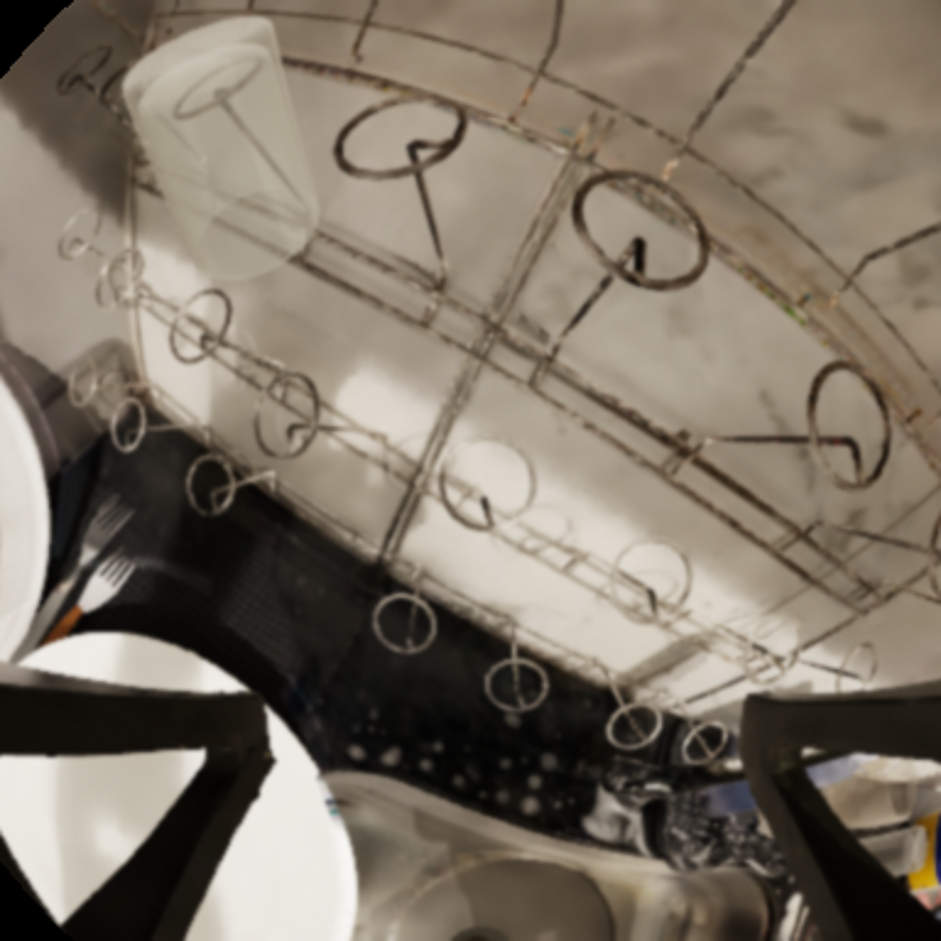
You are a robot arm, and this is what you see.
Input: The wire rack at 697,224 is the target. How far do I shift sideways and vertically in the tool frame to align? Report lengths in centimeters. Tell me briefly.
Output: Go 5.2 cm to the right and 11.7 cm up.
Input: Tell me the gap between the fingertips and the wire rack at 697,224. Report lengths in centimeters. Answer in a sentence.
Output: Measured from the fingertips, the wire rack is 13.0 cm away.
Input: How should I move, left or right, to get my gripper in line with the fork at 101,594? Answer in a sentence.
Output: With the gripper as reference, the fork at 101,594 sits to the left.
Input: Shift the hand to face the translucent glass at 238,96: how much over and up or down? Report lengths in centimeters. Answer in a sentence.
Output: The horizontal and vertical correction to target the translucent glass at 238,96 is 8.3 cm to the left and 16.6 cm up.
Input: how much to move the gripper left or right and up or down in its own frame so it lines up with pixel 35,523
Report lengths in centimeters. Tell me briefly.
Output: Move 33.6 cm to the left and 1.8 cm up.
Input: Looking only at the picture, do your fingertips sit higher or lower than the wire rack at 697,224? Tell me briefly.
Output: The fingertips are lower in the picture.
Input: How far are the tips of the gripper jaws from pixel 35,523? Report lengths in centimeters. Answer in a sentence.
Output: The Euclidean distance from the gripper fingertips to pixel 35,523 is 35.6 cm.
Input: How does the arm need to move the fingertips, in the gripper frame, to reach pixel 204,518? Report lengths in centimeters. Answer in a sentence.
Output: For the tool tip to get to pixel 204,518, move it 26.4 cm to the left, 2.3 cm up and 25.4 cm forward.
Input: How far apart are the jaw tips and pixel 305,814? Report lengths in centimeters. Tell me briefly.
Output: Right now, pixel 305,814 is 23.5 cm from the gripper tips.
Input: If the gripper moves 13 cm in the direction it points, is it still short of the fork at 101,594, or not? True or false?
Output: true
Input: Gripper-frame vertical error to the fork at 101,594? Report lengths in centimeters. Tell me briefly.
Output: The gripper should go 3.9 cm down.
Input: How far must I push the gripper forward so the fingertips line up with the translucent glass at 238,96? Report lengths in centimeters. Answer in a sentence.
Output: The along-axis distance from the fingertips to the translucent glass at 238,96 works out to 0.7 cm.
